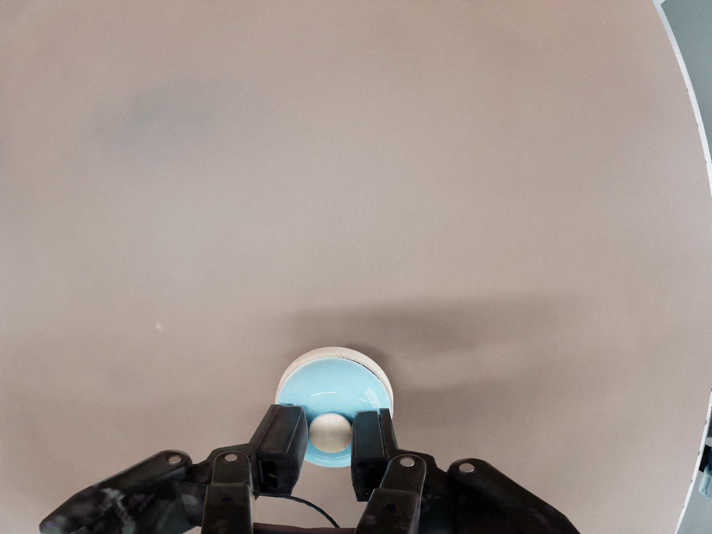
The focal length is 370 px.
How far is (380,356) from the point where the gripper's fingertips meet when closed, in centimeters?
7.3

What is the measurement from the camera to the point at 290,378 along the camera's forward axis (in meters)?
0.176

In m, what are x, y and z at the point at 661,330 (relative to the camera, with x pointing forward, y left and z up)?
(0.235, -0.261, -0.054)

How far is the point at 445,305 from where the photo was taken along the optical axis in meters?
0.229

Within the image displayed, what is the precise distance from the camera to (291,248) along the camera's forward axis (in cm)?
22.6

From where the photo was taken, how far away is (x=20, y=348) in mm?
220

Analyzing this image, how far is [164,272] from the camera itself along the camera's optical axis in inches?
8.81

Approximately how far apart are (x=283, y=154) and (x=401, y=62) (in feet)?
0.344

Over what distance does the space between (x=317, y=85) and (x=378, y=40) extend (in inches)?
2.24

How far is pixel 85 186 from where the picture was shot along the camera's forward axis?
22.1 cm

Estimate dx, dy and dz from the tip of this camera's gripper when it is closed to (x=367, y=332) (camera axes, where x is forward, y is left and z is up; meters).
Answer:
(0.065, -0.019, 0.034)

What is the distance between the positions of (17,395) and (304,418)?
29.8cm

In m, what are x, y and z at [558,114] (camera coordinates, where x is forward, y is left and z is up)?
(0.231, -0.152, 0.114)

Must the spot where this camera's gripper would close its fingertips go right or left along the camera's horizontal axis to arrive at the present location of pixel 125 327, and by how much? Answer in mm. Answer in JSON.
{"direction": "left", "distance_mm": 151}

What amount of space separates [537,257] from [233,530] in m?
0.234

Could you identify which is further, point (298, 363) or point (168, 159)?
point (168, 159)

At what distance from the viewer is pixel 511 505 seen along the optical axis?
3.01 inches

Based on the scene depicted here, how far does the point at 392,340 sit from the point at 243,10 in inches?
10.45

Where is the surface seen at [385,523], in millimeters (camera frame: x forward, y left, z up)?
(69, -7, -58)

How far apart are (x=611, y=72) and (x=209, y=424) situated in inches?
16.74

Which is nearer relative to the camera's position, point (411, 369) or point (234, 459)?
point (234, 459)

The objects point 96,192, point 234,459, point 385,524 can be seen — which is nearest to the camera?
point 385,524

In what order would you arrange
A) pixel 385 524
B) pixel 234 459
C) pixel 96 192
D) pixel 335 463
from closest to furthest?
pixel 385 524
pixel 234 459
pixel 335 463
pixel 96 192

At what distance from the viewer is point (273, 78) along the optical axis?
225 millimetres

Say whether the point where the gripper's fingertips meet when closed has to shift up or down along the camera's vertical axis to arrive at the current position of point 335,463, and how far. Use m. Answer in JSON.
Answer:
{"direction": "down", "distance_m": 0.023}

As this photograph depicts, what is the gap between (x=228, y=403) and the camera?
8.88 inches

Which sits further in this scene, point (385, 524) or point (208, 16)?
point (208, 16)
